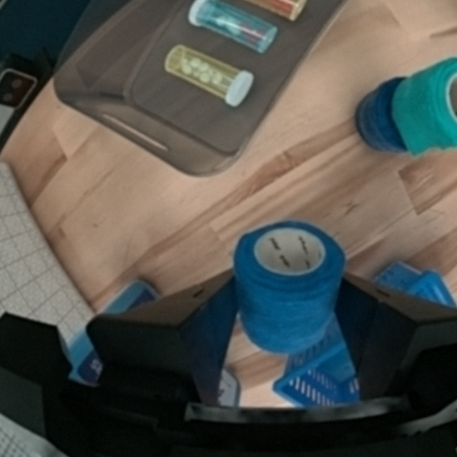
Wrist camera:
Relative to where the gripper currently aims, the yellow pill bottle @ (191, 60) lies 2.5 inches to the left and 4.5 inches up.
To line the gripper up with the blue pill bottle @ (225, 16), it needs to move 1.6 inches to the left.
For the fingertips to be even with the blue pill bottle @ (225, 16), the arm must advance 3.5 inches.
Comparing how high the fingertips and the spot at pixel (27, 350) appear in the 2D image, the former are higher.
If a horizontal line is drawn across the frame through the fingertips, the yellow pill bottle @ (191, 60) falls above it.
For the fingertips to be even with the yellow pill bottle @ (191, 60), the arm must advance 3.3 inches.
